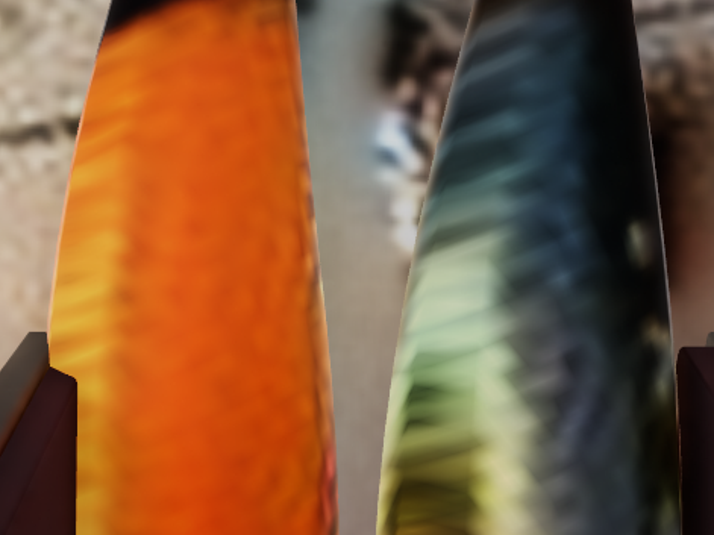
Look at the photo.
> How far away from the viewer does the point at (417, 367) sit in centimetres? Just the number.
8.0
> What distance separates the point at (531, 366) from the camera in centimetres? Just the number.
7.7
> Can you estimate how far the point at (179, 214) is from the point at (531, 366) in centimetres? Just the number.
3.2
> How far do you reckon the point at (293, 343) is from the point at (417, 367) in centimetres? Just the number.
1.1
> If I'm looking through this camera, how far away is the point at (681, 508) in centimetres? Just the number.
8.4
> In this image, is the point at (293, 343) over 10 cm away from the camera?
no
